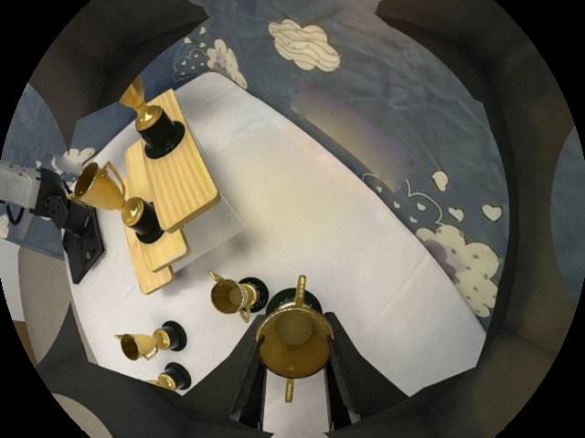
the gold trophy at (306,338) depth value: 10cm.
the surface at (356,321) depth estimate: 24cm.
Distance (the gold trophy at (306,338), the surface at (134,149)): 31cm.
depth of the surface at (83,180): 10cm.
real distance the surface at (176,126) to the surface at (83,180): 10cm.
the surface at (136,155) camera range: 22cm.
